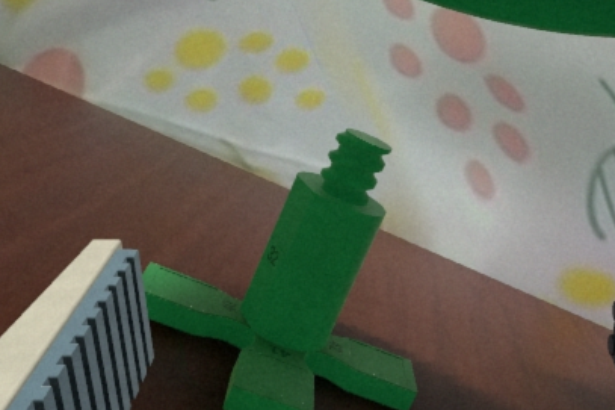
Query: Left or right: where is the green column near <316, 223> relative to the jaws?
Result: left
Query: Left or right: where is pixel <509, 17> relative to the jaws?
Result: right
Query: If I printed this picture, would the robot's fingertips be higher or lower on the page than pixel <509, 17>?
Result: lower
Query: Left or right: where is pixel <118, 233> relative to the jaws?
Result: left
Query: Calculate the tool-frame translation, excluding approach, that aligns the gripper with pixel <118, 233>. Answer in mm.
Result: left by 136 mm / down by 113 mm
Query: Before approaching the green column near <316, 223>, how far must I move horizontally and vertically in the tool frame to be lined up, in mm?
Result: left by 27 mm / down by 74 mm
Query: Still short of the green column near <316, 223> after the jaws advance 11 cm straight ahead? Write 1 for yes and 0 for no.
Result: 1
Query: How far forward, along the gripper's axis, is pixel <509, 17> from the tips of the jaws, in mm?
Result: 220 mm
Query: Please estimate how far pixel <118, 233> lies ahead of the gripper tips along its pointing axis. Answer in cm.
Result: 25.3 cm
